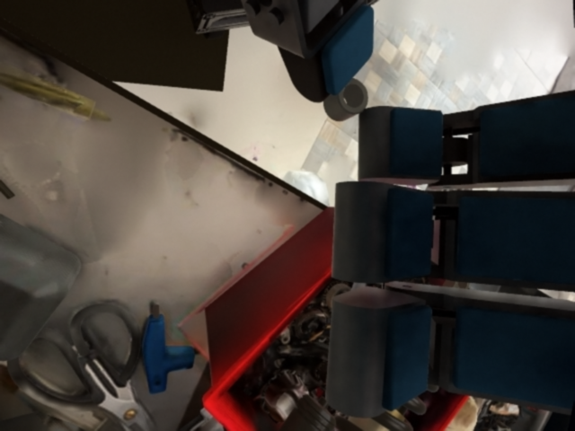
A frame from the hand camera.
Operator: distance camera the grey handled scissors at pixel <108, 391>
Robot: 31.9 centimetres
Operator: distance camera the red parts tray at pixel <260, 292>
Robot: 30.7 centimetres
Operator: distance camera point <382, 232>
Robot: 7.8 centimetres
Operator: distance camera point <20, 231>
Robot: 26.2 centimetres
Operator: distance camera point <565, 405>
Robot: 8.1 centimetres
